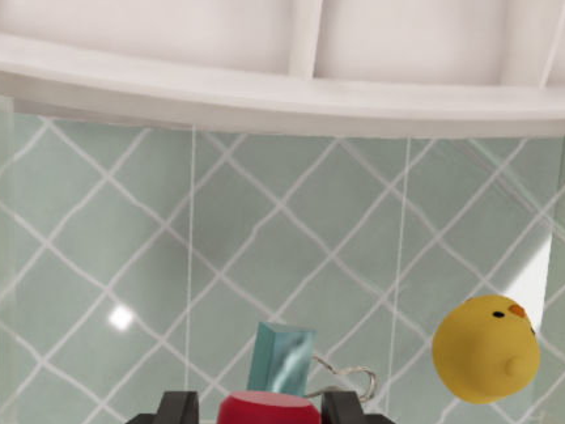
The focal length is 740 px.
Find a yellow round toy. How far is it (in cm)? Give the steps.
Position in the image: (467, 344)
Edges: (435, 368), (533, 329)
Apparent span = √((533 − 435)² + (368 − 329)²) = 105 px
Actual span ≈ 3.6 cm
Distance from the camera = focal length × actual span ÷ apparent span = 740 × 3.6 ÷ 105 = 25.4 cm
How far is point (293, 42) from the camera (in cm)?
18.4
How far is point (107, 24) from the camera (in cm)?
18.1
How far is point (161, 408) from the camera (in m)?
0.143
